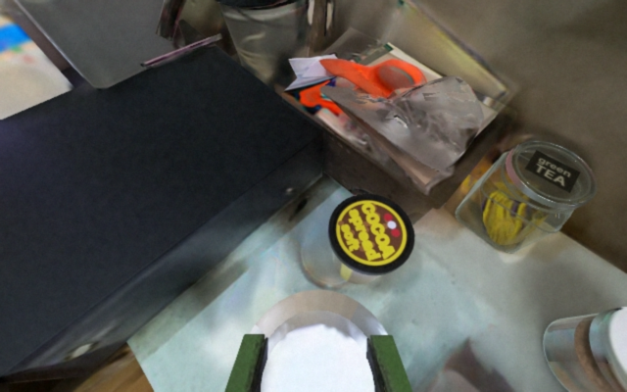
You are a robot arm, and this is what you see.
Operator: Work out how far left or right the glass jar seen at (x=491, y=210) is from the claw. Give it in cm. Just the number. Positive means right.
Robot: 24.0
Operator: Work out how far left or right the small white-lidded jar seen at (x=564, y=347) is from the claw. Give it in cm. Just the number. Positive means right.
Robot: 28.5
Operator: Work out how far left or right the orange scoop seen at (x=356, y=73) is from the claw. Give it in cm. Just the number. Use signs: + is right.
Robot: 5.9
